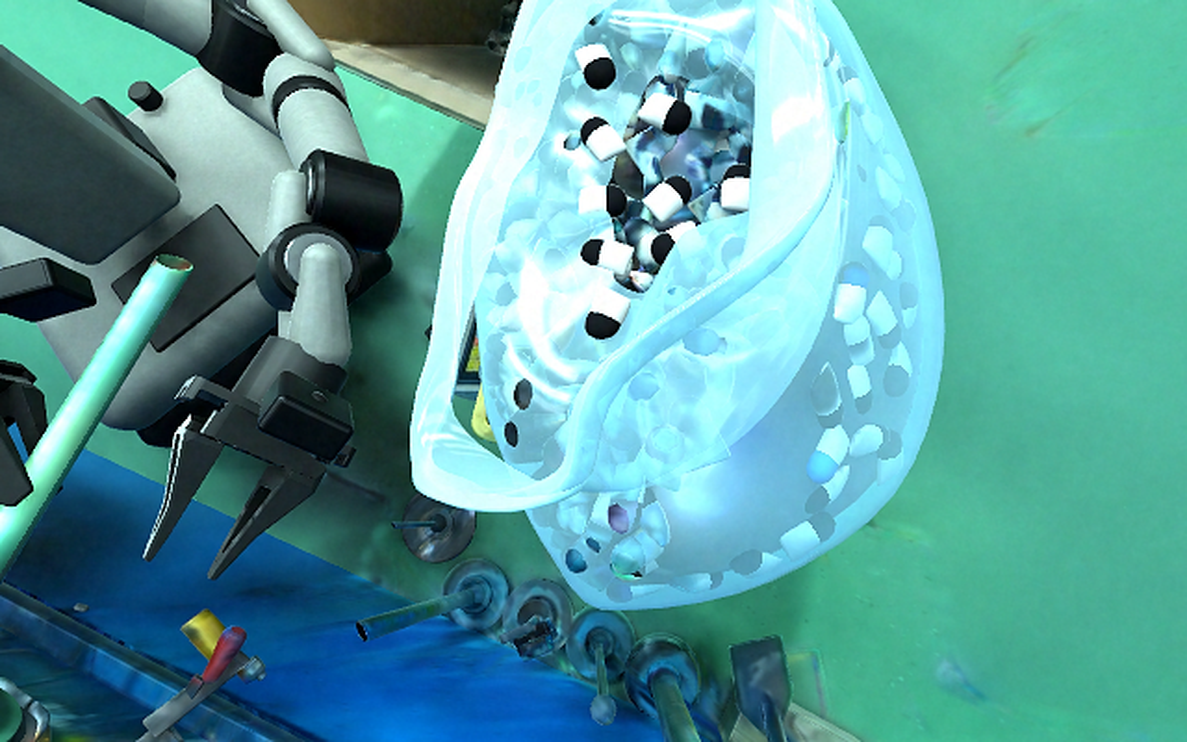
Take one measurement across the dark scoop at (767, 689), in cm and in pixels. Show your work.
Physical span ≈ 7.9 cm
Opposite edges: (734, 694), (793, 686)
Apparent span = √((793 - 734)² + (694 - 686)²) = 60 px
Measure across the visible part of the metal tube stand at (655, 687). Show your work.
Physical span ≈ 10.8 cm
Opposite edges: (625, 687), (700, 687)
Apparent span = 700 - 625 = 75 px
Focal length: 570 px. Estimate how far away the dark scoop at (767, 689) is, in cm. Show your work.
Distance from the camera = focal length × physical span / apparent span = 570 × 7.9 / 60 = 75.0 cm
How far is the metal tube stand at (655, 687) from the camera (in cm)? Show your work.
Distance from the camera = focal length × physical span / apparent span = 570 × 10.8 / 75 = 82.1 cm
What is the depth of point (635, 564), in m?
0.297
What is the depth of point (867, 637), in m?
0.848
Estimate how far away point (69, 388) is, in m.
1.051
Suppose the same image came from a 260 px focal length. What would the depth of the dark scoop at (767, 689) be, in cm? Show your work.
Distance from the camera = focal length × physical span / apparent span = 260 × 7.9 / 60 = 34.2 cm
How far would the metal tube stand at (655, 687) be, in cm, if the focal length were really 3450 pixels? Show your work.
Distance from the camera = focal length × physical span / apparent span = 3450 × 10.8 / 75 = 496.8 cm
